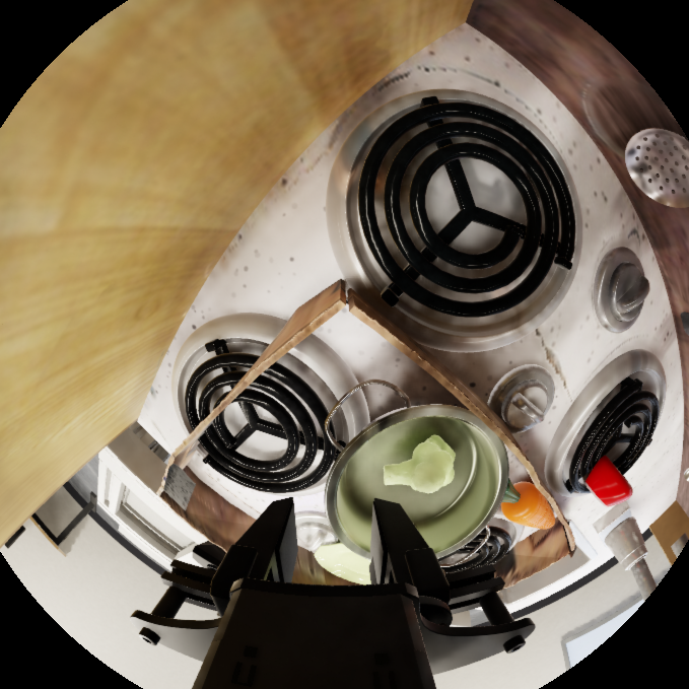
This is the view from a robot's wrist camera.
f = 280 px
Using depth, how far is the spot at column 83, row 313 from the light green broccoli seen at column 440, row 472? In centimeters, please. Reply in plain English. Just about 15.4 cm.
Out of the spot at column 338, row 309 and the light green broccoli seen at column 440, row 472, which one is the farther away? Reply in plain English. The light green broccoli seen at column 440, row 472 sits farther back.
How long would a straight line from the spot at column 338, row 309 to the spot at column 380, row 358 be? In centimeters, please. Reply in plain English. About 5.5 cm apart.
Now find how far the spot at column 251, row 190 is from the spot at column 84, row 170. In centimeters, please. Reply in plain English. Just about 7.8 cm.
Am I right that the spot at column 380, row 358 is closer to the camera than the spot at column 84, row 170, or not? No
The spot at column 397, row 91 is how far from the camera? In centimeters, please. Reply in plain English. It's roughly 9.1 cm from the lens.
